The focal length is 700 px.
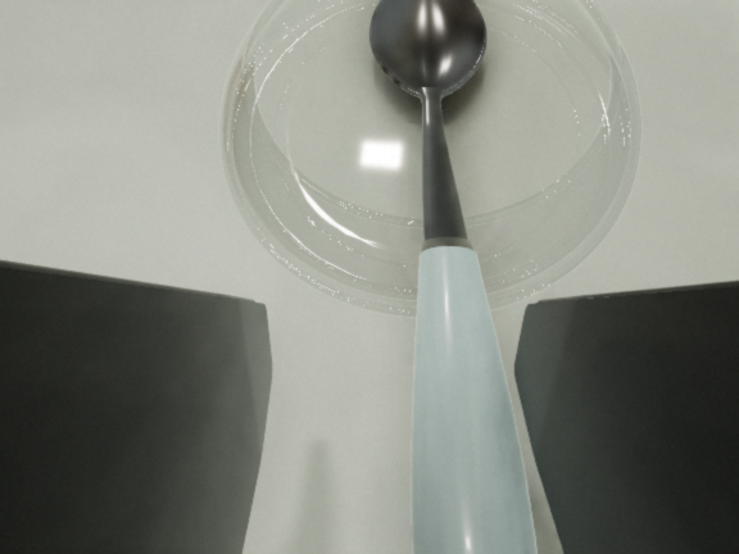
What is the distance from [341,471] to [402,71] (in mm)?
91

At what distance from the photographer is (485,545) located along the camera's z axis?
78 mm

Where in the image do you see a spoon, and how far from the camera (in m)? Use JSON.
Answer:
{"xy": [452, 414], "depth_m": 0.089}

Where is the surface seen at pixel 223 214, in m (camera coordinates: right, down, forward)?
(-0.033, -0.014, 0.156)

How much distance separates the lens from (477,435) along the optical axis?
3.41 inches

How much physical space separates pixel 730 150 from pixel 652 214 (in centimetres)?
2.6

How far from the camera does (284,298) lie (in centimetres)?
14.8

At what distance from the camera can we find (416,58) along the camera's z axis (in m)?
0.166

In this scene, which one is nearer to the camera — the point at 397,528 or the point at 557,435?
the point at 557,435

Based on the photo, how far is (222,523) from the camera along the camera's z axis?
61 millimetres

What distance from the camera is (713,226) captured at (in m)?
0.152

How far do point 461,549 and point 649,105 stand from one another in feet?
0.411

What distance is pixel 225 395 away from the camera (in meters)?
0.060

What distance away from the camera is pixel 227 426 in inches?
2.42

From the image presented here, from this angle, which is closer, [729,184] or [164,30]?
[729,184]

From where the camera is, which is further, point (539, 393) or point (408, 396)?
point (408, 396)

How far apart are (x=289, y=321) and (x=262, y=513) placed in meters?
0.038

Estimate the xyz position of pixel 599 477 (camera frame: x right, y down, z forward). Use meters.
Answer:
(0.020, 0.017, 0.060)
